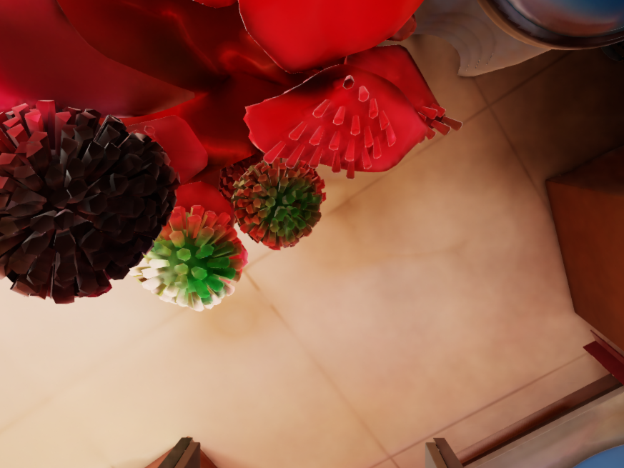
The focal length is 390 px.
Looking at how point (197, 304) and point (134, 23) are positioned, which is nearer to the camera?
point (197, 304)

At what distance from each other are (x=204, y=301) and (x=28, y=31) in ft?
0.717

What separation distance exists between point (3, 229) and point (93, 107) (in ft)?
0.387

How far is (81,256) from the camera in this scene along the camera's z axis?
235 mm

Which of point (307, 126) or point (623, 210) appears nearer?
point (307, 126)

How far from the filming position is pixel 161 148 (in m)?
0.269

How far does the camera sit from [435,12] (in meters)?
0.540

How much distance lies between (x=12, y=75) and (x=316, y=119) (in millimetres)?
201

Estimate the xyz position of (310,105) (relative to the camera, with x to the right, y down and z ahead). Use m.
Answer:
(-0.001, -0.096, 0.289)

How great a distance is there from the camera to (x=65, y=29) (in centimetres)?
26.6

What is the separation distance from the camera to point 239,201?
371 millimetres

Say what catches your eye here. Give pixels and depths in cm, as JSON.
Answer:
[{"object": "dark brown spiky ball", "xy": [61, 190], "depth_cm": 20.7}]

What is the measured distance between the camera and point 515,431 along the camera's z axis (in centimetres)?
79.8

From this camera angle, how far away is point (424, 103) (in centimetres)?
37.4

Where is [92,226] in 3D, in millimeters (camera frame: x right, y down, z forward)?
(-121, -5, 219)

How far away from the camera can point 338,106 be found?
28.7cm

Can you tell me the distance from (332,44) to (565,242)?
27.95 inches

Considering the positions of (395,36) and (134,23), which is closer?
(395,36)
